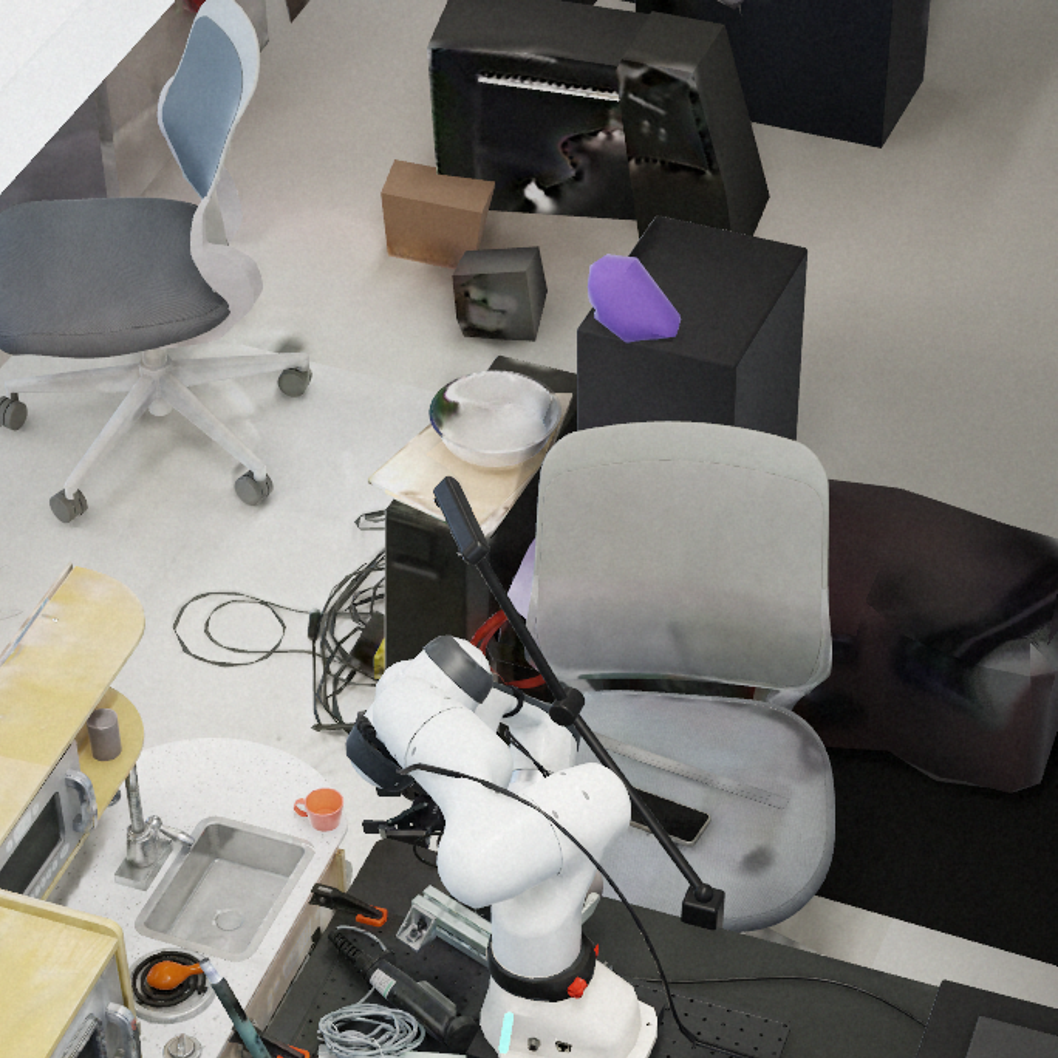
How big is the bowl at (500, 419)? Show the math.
Real size ≈ 22.0 cm
Opposite edges: (430, 419), (559, 419)
Apparent size = 559 - 430 = 129 px
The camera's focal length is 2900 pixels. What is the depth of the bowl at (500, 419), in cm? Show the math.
Depth = focal length * real size / apparent size = 2900 * 22.0 / 129 = 494.6 cm
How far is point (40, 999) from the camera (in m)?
3.430
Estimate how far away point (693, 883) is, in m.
3.881
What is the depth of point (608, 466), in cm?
442.3
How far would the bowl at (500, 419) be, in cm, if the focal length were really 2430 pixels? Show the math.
Depth = focal length * real size / apparent size = 2430 * 22.0 / 129 = 414.4 cm
